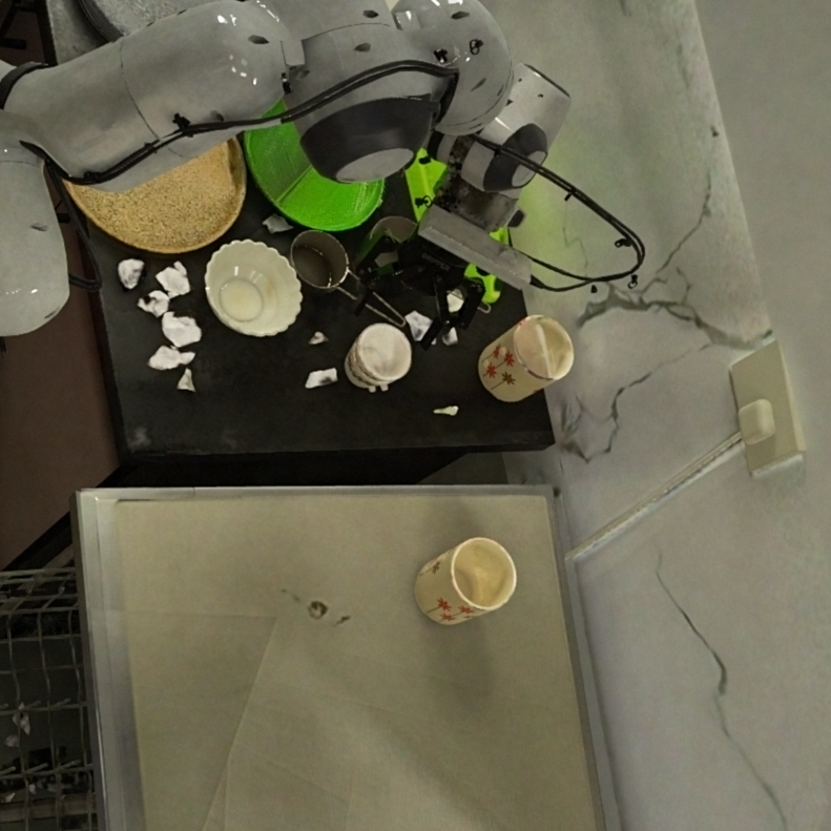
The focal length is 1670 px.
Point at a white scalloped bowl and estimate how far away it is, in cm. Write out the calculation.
Position in the image: (255, 306)
Edge pixels: (249, 239), (257, 336)
Size in the image = √((257 - 249)² + (336 - 239)²) = 97 px
Real size ≈ 11.6 cm
Distance from the camera = focal length · real size / size in the image = 1670 · 11.6 / 97 = 199.7 cm
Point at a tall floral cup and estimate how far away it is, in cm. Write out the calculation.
Position in the image: (505, 370)
Edge pixels: (485, 386), (566, 332)
Size in the image = √((566 - 485)² + (386 - 332)²) = 97 px
Real size ≈ 12.0 cm
Distance from the camera = focal length · real size / size in the image = 1670 · 12.0 / 97 = 206.6 cm
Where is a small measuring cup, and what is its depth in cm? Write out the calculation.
Position in the image: (306, 257)
Edge pixels: (303, 232), (331, 291)
Size in the image = √((331 - 303)² + (291 - 232)²) = 65 px
Real size ≈ 7.6 cm
Distance from the camera = focal length · real size / size in the image = 1670 · 7.6 / 65 = 195.3 cm
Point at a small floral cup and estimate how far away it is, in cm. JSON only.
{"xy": [381, 345], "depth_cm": 195.8}
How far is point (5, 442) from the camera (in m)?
2.182
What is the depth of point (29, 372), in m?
2.075
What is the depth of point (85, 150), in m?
1.326
